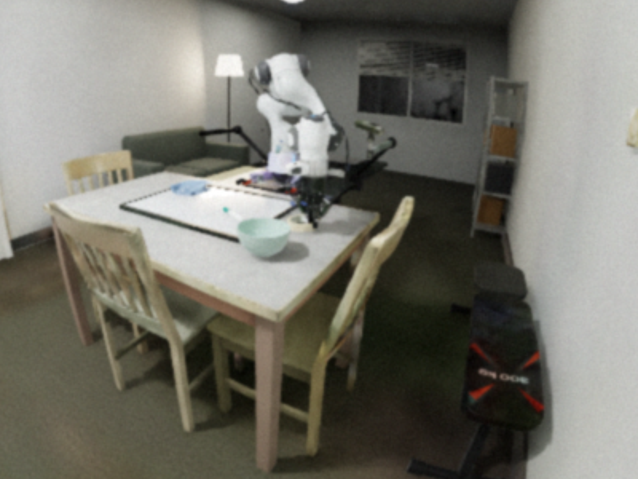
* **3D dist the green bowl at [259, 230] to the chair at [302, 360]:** 0.409 metres.
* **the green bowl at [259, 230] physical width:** 0.134 metres.
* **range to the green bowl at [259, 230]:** 1.050 metres.
